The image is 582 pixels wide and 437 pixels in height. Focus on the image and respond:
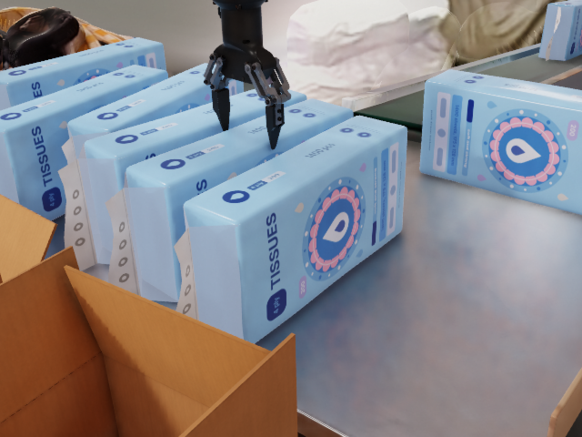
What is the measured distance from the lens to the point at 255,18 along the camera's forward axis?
82.1 centimetres

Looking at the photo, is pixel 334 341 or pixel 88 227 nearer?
pixel 334 341

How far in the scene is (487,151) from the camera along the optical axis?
107.6cm

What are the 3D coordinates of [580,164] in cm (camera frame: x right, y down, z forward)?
(41.2, -7.7, 99.1)

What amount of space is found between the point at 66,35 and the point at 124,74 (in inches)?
11.78

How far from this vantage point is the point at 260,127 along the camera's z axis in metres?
0.93

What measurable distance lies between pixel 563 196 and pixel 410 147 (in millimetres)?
325

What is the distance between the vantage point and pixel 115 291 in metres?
0.65

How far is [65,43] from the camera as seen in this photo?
1399 mm

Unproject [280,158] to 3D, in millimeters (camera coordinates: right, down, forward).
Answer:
(-13, -72, 835)

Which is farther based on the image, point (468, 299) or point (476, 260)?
point (476, 260)

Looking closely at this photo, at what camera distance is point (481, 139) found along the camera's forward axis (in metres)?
1.07

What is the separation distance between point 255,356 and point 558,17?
181.2cm

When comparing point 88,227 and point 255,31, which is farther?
point 88,227

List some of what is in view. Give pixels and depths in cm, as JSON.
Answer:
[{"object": "light blue tissue pack", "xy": [245, 280], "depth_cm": 73.0}]

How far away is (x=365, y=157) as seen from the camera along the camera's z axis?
85.6 centimetres

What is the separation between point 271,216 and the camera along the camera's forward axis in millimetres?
735

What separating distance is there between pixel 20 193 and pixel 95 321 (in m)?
0.36
